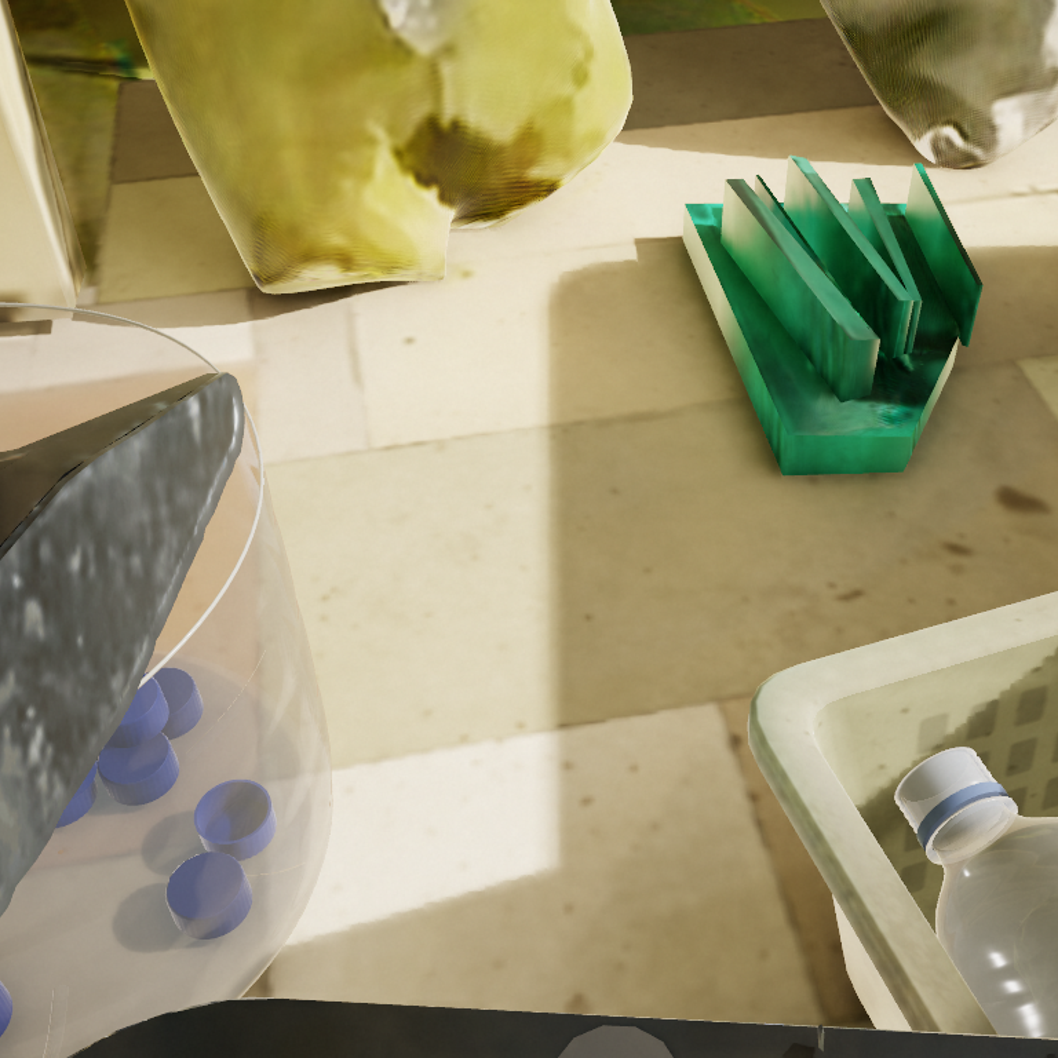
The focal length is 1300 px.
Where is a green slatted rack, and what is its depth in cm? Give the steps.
Location: (841, 327)
Opposite edges: (734, 359), (969, 259)
Apparent size = √((969 − 734)² + (359 − 259)²) = 255 px
Actual size ≈ 14.3 cm
Depth = focal length × actual size / apparent size = 1300 × 14.3 / 255 = 72.9 cm
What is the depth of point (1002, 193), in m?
0.901
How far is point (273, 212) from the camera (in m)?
0.734
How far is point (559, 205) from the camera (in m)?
0.885
